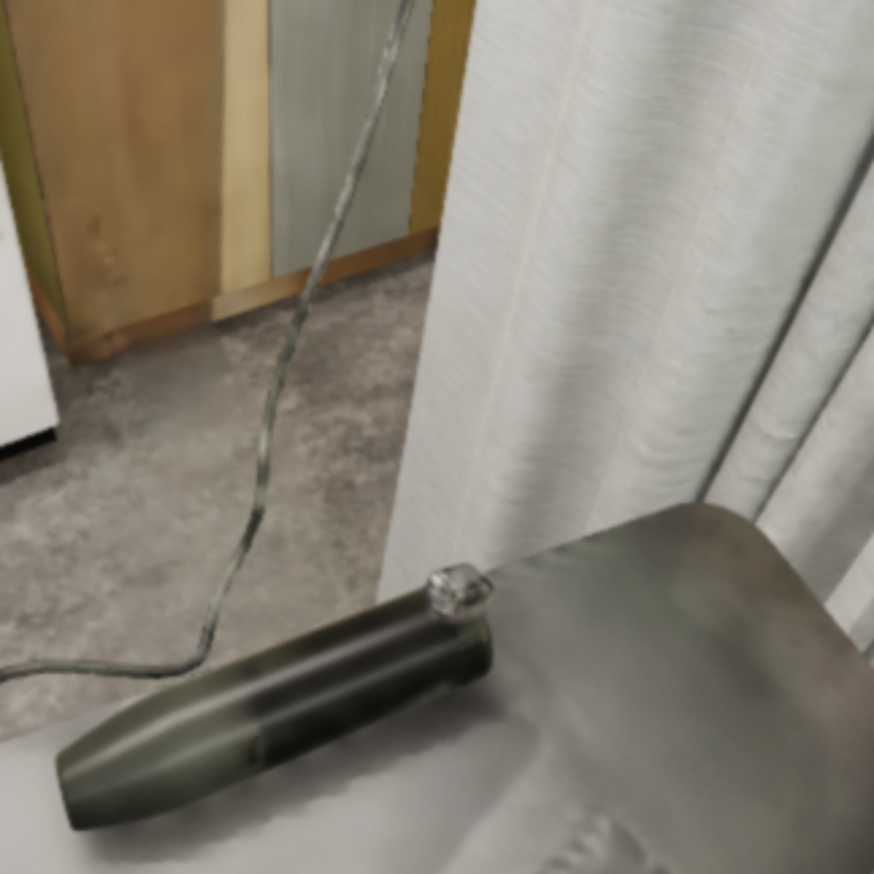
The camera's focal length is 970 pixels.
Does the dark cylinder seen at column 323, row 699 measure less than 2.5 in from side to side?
yes

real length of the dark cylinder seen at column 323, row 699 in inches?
~5.9 in

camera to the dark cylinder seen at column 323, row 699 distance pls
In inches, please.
~13.1 in

